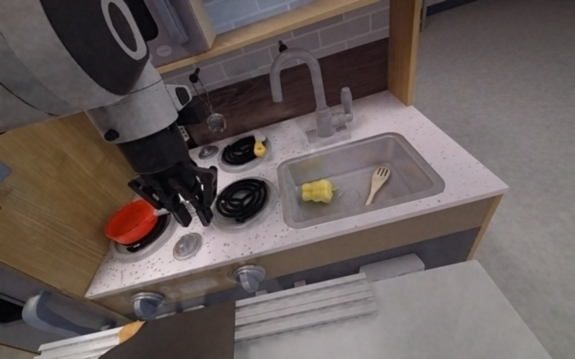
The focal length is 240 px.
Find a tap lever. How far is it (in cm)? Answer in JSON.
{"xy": [346, 103], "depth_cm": 49.5}
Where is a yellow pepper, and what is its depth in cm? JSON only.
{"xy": [324, 193], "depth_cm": 47.0}
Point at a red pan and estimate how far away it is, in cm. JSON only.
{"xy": [118, 229], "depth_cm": 46.8}
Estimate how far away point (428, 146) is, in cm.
45.2
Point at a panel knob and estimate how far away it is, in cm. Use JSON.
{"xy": [142, 311], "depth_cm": 41.5}
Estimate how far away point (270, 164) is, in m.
0.537
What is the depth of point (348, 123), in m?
0.573
